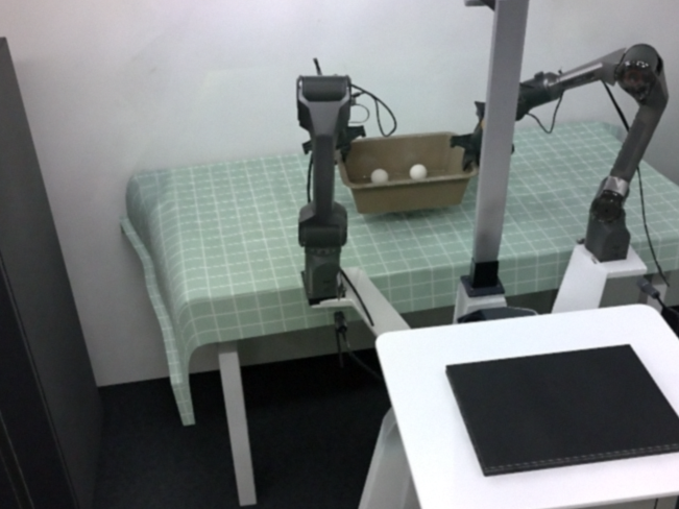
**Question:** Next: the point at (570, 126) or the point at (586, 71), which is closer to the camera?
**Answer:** The point at (586, 71)

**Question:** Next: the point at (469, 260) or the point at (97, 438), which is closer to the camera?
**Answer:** The point at (469, 260)

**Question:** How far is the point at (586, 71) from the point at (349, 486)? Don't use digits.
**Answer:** One hundred twenty-four centimetres

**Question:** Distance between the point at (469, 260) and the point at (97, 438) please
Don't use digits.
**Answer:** One hundred twenty-two centimetres

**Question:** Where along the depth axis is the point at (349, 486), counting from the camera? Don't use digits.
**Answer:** Two hundred twenty-three centimetres

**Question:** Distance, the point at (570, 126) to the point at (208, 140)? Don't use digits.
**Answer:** One hundred one centimetres

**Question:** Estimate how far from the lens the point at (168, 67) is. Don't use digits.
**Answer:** Two hundred seven centimetres

